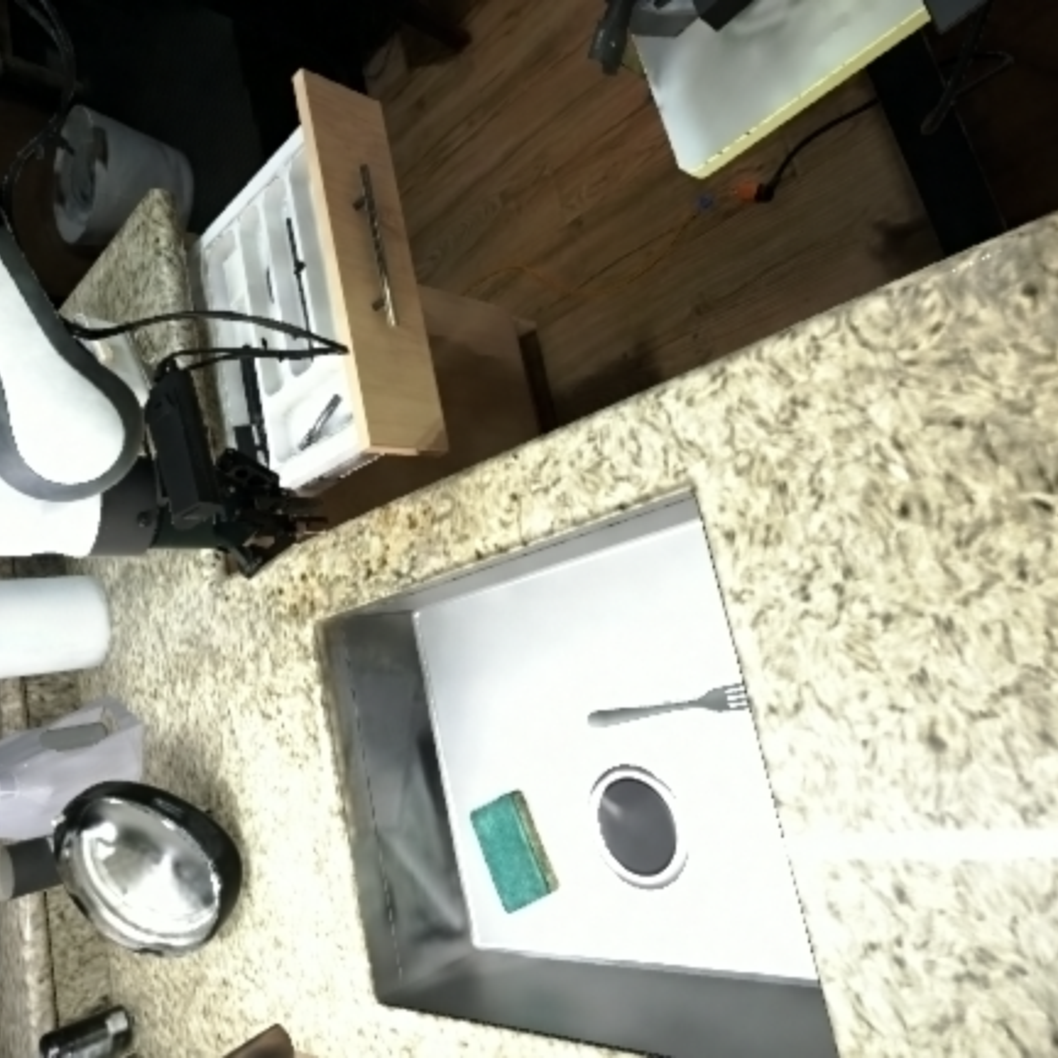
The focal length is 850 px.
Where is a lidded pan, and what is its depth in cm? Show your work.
Position in the image: (153, 846)
Edge pixels: (78, 793), (217, 932)
Size in pixels = √((217 - 78)² + (932 - 793)²) = 197 px
Physical size ≈ 23.0 cm
Distance = focal length · physical size / size in pixels = 850 · 23.0 / 197 = 99.2 cm
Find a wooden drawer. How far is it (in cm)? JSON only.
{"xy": [390, 393], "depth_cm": 93.6}
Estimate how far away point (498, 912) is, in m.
0.917
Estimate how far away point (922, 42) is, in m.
1.172
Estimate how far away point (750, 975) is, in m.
0.707
